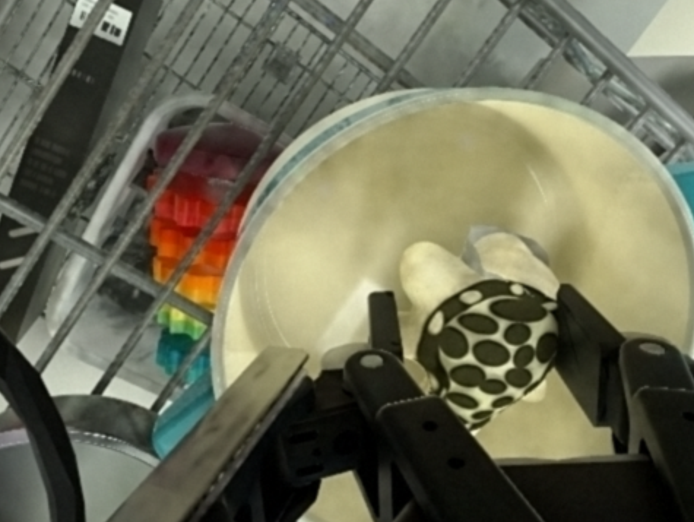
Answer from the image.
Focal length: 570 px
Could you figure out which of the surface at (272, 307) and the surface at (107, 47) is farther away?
the surface at (107, 47)
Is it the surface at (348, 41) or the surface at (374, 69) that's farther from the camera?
the surface at (374, 69)
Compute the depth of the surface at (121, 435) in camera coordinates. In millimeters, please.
175 mm
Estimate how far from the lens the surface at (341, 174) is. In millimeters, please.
177 mm
